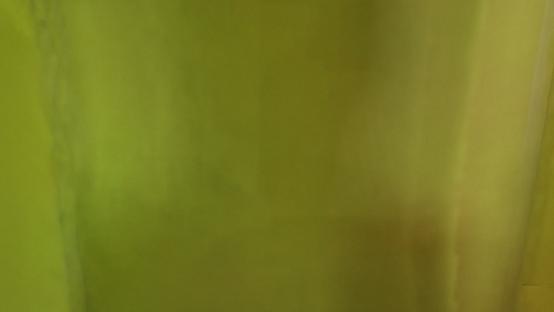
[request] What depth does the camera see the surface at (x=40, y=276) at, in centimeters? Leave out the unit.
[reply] 8.9
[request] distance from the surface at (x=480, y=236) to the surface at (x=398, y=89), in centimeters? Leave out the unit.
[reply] 3.6
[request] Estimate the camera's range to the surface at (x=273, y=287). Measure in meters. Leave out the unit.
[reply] 0.104
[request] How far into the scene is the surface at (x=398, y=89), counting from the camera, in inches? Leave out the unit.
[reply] 3.6
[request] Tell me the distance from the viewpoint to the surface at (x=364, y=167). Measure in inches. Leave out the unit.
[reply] 3.8
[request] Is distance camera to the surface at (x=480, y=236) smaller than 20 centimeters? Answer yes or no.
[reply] Yes
